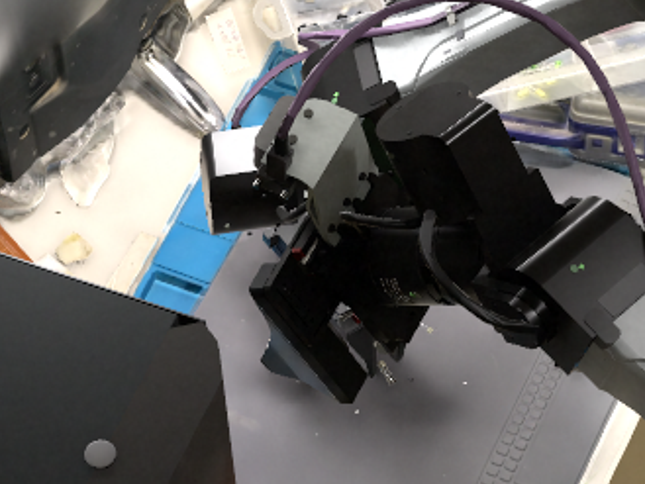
From where the picture was taken, point (220, 151) is about 189 cm away.
From where the picture was taken, point (385, 130) is about 158 cm away.
From where the picture was taken, point (542, 471) is about 203 cm away.
From where the picture was taken, point (240, 449) is about 204 cm away.
